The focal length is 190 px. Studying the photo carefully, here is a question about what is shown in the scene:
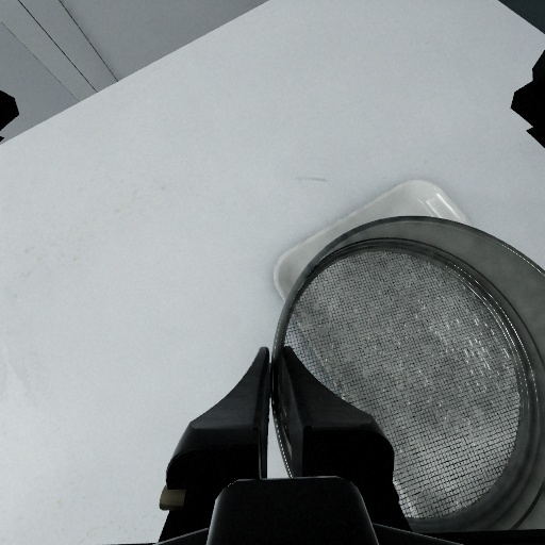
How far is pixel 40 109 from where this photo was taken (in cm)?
52.6

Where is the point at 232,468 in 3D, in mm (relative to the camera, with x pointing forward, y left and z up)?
(45, 10, -47)

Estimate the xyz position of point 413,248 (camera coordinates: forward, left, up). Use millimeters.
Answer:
(164, -123, 21)

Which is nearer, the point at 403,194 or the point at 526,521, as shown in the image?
the point at 526,521

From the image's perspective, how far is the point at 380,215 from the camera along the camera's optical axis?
200 millimetres

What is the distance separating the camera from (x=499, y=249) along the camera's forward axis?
5.20 inches

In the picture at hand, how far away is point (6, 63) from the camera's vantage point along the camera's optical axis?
0.442m

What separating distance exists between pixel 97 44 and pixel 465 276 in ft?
3.030

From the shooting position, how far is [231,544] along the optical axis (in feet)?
0.070

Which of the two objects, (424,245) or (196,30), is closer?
(424,245)

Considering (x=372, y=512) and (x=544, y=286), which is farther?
(x=544, y=286)

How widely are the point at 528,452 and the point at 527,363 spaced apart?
59mm

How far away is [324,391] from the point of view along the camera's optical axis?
2.79 inches

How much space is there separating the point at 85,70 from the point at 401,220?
87.5cm

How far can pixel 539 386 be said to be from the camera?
13.8 cm

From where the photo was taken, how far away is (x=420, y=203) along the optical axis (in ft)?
0.656

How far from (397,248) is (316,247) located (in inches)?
2.77
